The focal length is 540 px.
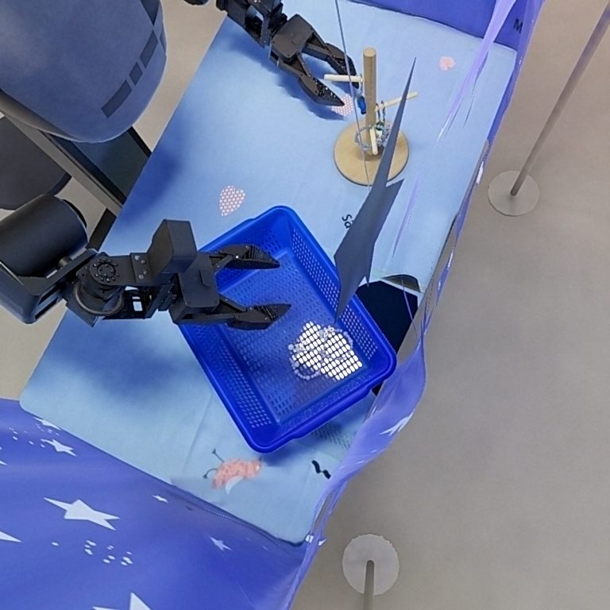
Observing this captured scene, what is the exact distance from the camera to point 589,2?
6.215 feet

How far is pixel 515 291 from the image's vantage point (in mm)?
1666

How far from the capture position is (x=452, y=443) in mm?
1574

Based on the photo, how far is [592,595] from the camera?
1.431 metres

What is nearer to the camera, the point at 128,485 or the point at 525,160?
the point at 128,485

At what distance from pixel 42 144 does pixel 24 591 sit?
2.791ft

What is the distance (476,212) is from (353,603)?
4.058ft

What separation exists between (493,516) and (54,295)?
136.5cm

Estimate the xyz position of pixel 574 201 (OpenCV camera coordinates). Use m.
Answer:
(0.863, -0.332, 1.715)

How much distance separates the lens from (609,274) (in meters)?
1.642

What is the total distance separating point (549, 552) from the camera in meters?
1.469

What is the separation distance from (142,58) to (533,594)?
5.154 ft

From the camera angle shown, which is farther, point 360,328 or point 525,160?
point 525,160

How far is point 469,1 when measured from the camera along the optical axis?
1.002 m

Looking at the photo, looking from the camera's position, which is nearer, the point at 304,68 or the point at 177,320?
the point at 177,320

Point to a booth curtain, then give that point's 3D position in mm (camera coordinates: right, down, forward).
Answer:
(365, 445), at (57, 131, 500)

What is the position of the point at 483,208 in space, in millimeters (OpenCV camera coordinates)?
(582, -315, 1749)

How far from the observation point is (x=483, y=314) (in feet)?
5.447
